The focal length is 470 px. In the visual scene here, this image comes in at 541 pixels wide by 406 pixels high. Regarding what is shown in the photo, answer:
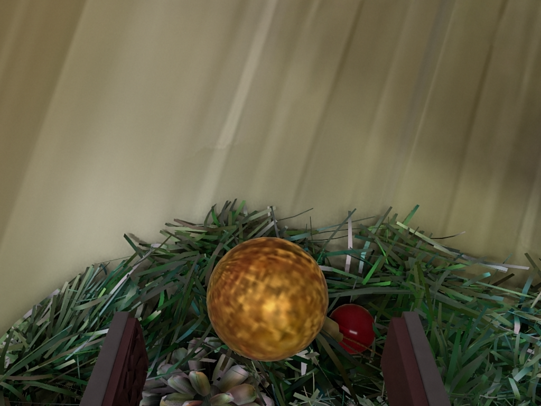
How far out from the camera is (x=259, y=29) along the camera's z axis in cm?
21.7

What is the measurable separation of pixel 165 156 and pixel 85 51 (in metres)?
0.059

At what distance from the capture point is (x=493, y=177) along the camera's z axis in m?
0.222

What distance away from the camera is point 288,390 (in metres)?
0.180

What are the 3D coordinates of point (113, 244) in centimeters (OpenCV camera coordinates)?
(-6.9, 1.8, 20.8)

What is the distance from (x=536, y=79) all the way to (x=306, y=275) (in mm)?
166

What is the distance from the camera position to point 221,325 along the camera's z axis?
0.457ft

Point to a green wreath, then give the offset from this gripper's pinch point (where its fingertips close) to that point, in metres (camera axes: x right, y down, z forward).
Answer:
(174, 371), offset (-0.031, 0.021, 0.037)

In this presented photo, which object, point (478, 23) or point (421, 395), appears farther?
point (478, 23)

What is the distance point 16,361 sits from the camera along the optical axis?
17.5cm

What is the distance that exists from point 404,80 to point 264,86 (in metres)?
0.066

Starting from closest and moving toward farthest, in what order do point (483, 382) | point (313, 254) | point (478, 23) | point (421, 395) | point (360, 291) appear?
point (421, 395)
point (483, 382)
point (360, 291)
point (313, 254)
point (478, 23)

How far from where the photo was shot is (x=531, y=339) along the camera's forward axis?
16.1cm

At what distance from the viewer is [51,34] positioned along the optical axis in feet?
0.688

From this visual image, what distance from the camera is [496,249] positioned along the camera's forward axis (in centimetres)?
22.1

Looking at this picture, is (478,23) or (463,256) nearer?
(463,256)

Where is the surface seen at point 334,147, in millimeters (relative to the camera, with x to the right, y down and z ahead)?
(29, -25, 217)

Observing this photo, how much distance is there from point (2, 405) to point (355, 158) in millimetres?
167

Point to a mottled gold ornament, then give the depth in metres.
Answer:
(254,277), 0.135 metres
